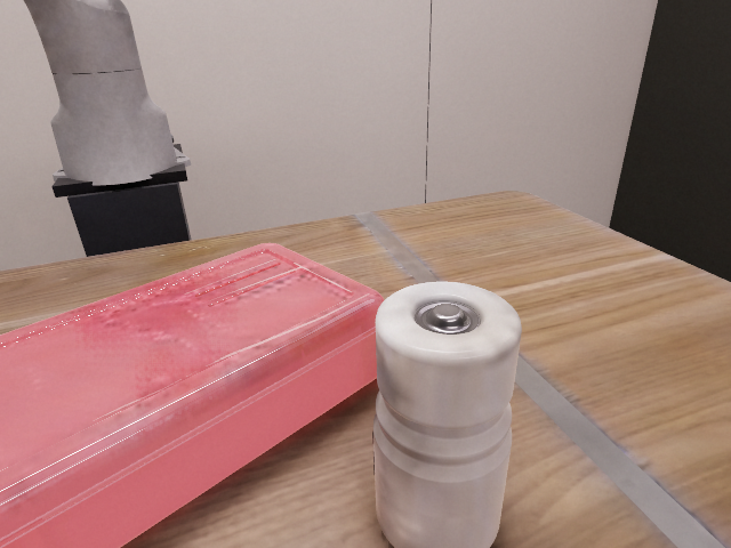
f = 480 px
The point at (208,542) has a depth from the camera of twenty centimetres.
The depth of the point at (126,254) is forty-six centimetres.
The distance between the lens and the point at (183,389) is twenty centimetres.
